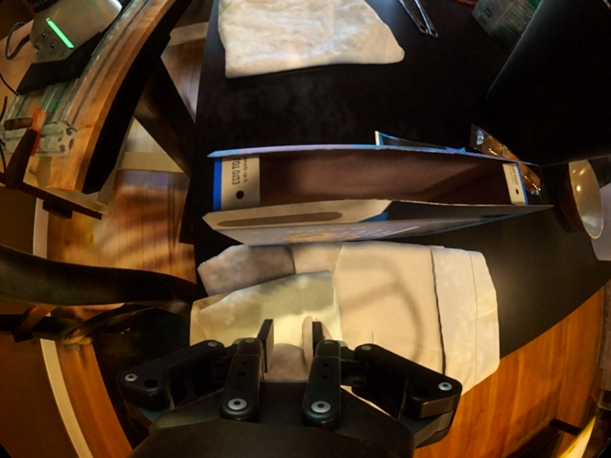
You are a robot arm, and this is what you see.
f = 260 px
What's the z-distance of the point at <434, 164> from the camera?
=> 6.4in or so.
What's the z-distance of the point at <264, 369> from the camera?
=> 5.1in or so.
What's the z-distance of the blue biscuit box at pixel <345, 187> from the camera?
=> 8.7in or so.
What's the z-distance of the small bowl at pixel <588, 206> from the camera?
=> 11.4in or so.
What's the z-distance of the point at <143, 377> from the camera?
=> 3.0in or so.
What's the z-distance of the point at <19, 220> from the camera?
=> 27.4in or so.
